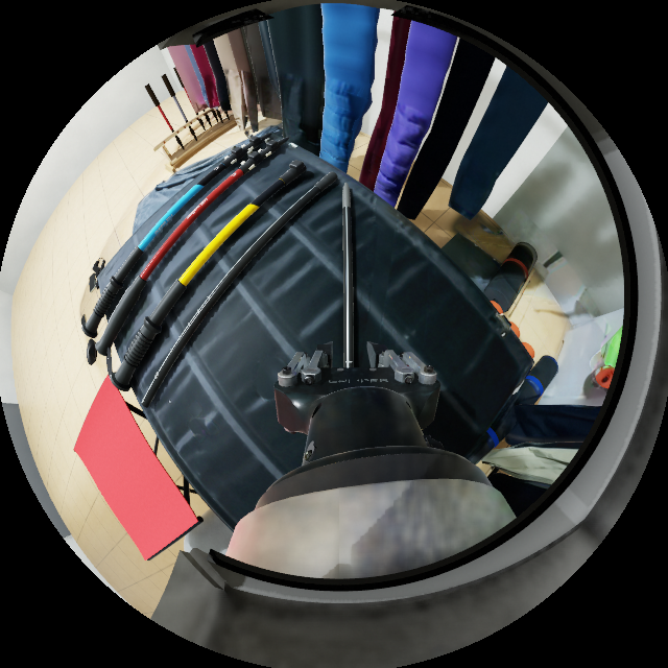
From where the picture was taken, the blue trekking pole at (106, 295) is about 11.8 inches away.
A straight line from the blue trekking pole at (106, 295) to the spot at pixel (430, 459) would be 21.3 inches long.
The estimated depth of the rolled black mat at (521, 265) from the camera is 28.7 inches.
A string stretched from the rolled black mat at (521, 265) to the red trekking pole at (129, 294) would measure 48.8 inches.
In camera coordinates, the spot at pixel (255, 195) has a depth of 14.0 inches.
